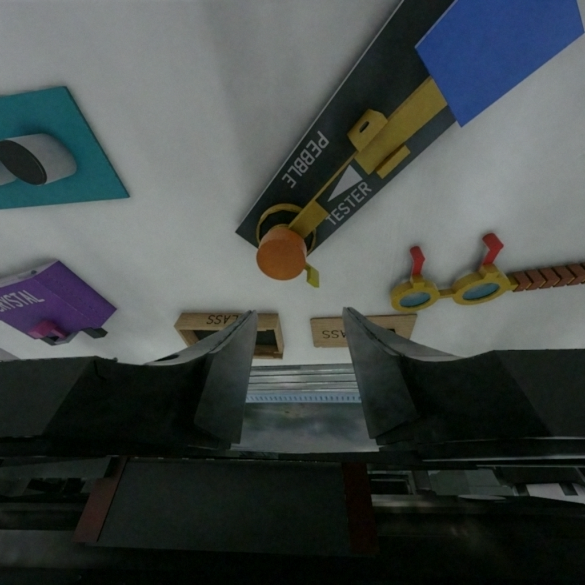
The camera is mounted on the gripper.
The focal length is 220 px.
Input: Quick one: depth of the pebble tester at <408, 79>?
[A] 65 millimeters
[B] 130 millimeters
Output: [B]
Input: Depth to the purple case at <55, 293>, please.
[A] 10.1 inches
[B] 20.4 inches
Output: [A]
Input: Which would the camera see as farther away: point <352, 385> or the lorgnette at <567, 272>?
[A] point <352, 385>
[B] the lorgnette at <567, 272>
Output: [A]
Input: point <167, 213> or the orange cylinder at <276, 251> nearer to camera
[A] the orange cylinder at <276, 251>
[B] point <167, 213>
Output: [A]
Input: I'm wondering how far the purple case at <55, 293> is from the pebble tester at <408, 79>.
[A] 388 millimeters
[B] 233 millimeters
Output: [A]
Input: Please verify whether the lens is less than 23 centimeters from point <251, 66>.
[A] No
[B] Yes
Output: [B]
